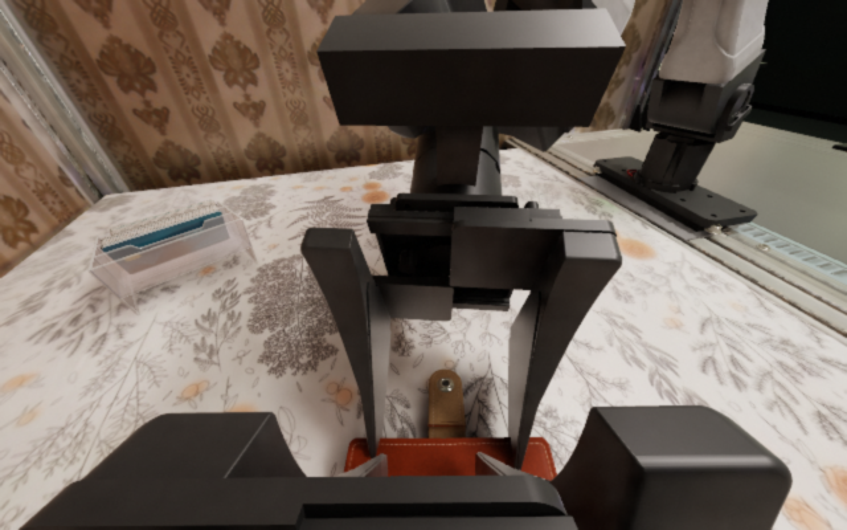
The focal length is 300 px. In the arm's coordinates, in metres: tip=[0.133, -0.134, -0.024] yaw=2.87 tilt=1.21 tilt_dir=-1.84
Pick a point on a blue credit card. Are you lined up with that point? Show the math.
Blue credit card: pixel (131, 241)
Spot straight below the gripper: (431, 472)
Error right in the picture: about -0.239 m
Error up in the picture: about 0.150 m
Picture right, in the arm's axes = (cos(yaw), sin(yaw)) = (cos(2.87), sin(2.87)) = (-0.963, 0.268)
Picture up, in the arm's axes = (-sin(yaw), cos(yaw)) = (-0.268, -0.963)
Move = error right * picture right + error up * picture up = -0.239 * (-0.963, 0.268) + 0.150 * (-0.268, -0.963) = (0.190, -0.209) m
New position = tip + move = (0.133, -0.134) + (0.190, -0.209) = (0.323, -0.343) m
Length of the move = sqrt(0.190^2 + (-0.209)^2) = 0.282 m
Lined up (within 0.02 m)? 0.282 >= 0.02, so no
